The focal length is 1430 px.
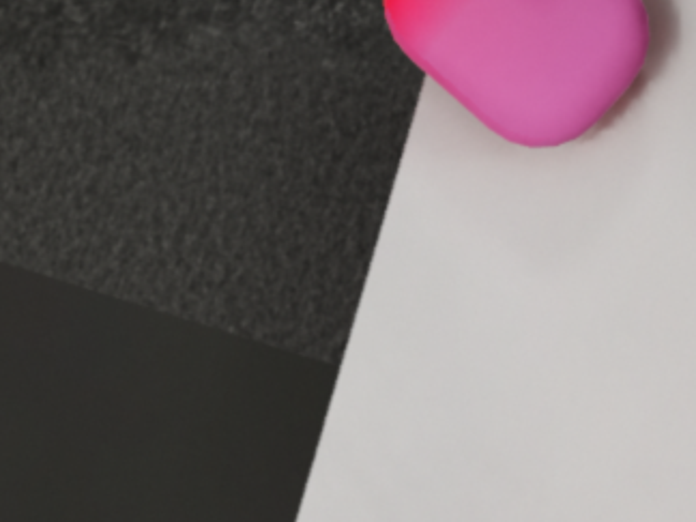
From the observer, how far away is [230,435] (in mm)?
1341

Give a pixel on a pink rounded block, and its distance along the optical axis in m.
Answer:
(542, 84), 0.536 m

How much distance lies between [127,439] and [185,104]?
12.42 inches

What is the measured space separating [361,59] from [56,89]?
11.25 inches

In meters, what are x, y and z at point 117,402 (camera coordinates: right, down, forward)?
(-0.211, 0.131, 1.355)

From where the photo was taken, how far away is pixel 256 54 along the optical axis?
135.9 cm

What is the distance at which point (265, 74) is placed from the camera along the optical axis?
1.357 meters

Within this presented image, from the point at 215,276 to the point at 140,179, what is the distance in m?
0.115

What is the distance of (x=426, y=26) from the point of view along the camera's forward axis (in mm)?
544

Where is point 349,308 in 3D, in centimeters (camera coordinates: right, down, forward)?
(0.2, 4.4, 133.5)

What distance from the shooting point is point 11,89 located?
1.384 metres

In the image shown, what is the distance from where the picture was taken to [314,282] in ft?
4.397

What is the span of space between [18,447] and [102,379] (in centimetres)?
9.9

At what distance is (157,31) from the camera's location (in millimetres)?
1371

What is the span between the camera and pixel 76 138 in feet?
4.509
